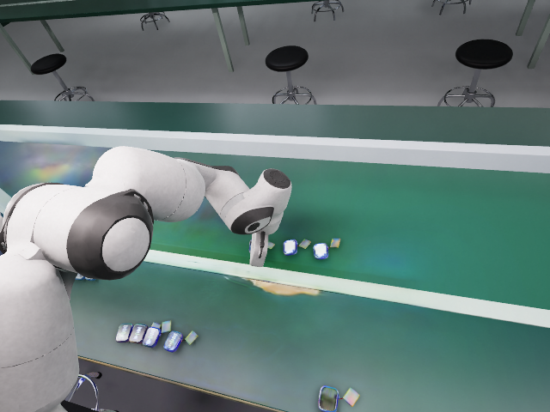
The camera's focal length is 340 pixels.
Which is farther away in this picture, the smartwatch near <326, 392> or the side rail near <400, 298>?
The side rail is deeper.
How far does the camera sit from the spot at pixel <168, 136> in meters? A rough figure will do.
The depth is 1.4 m.
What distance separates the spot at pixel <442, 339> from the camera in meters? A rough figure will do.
Close to 0.8 m.
